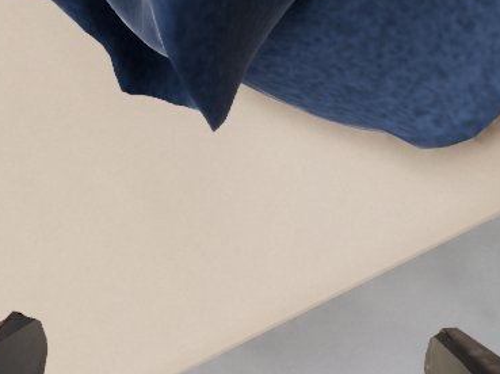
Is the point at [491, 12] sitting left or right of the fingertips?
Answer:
That's right.
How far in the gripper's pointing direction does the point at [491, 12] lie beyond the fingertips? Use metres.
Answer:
0.117 metres or so.
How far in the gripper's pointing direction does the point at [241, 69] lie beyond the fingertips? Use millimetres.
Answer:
92 millimetres ahead.
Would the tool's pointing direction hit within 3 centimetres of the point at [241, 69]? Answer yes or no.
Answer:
yes
